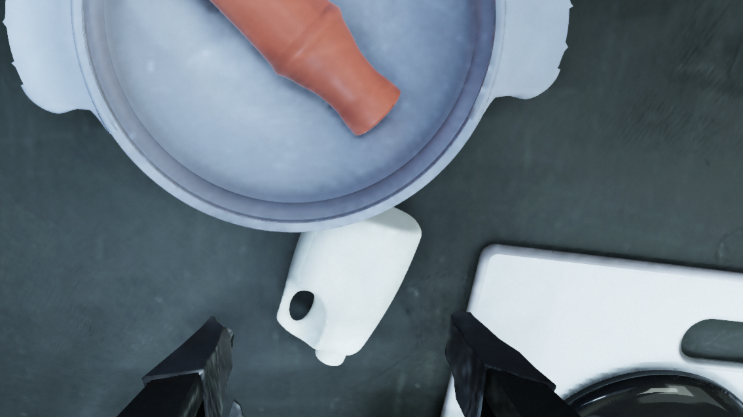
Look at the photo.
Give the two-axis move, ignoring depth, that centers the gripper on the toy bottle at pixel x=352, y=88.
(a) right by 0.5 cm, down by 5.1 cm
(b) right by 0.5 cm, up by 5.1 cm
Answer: b
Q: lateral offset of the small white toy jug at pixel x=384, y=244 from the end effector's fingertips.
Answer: right by 1.8 cm
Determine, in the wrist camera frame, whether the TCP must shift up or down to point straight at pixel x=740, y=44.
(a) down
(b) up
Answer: b
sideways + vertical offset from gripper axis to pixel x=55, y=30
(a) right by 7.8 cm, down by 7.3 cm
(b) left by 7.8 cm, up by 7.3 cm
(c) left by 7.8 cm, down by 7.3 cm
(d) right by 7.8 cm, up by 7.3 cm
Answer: b
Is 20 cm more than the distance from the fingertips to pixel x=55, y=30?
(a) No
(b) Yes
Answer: b
